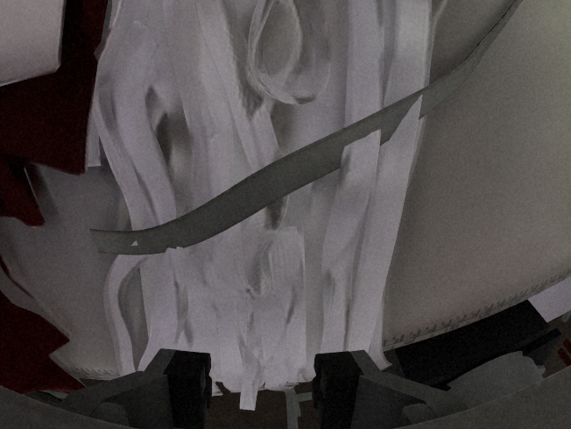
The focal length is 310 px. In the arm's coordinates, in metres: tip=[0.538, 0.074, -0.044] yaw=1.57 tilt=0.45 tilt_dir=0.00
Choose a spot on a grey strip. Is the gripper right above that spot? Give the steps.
Grey strip: at (108, 242)
Spot straight below the gripper: (262, 310)
Offset right in the image ≈ -0.060 m
Offset up in the image ≈ 0.021 m
Image right, in the arm's axes = (cos(yaw), sin(yaw)) = (cos(1.57), sin(1.57)) = (0.001, 1.000)
Image up, in the arm's axes = (-sin(yaw), cos(yaw)) = (-1.000, 0.001)
Move = offset right × image right + offset up × image up = -0.060 × (0.001, 1.000) + 0.021 × (-1.000, 0.001) = (-0.021, -0.060) m
Goal = tip + move = (0.538, 0.074) + (-0.021, -0.060) = (0.517, 0.014) m
Distance to move = √((-0.021)² + (-0.060)²) = 0.064 m
Lined up (within 0.02 m)? 0.064 ≥ 0.02, so no
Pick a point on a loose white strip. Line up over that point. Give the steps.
Loose white strip: at (254, 379)
Spot straight below the gripper: (262, 310)
Offset right in the image ≈ -0.003 m
Offset up in the image ≈ -0.050 m
Image right, in the arm's axes = (cos(yaw), sin(yaw)) = (cos(1.57), sin(1.57)) = (0.001, 1.000)
Image up, in the arm's axes = (-sin(yaw), cos(yaw)) = (-1.000, 0.001)
Move = offset right × image right + offset up × image up = -0.003 × (0.001, 1.000) + (-0.050) × (-1.000, 0.001) = (0.050, -0.003) m
Goal = tip + move = (0.538, 0.074) + (0.050, -0.003) = (0.588, 0.071) m
Distance to move = √(0.050² + (-0.003)²) = 0.050 m
Lined up before moving (within 0.02 m)? 0.050 ≥ 0.02, so no
